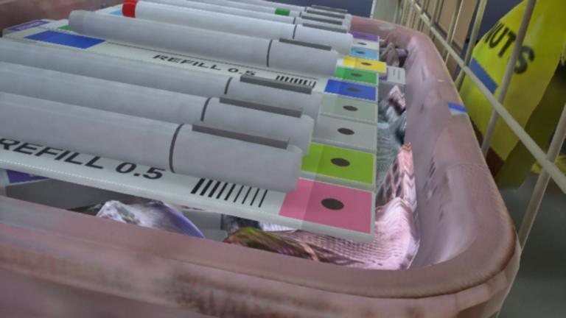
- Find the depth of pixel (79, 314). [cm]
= 13.6
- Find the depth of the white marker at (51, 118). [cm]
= 14.2
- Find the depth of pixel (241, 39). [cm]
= 25.8
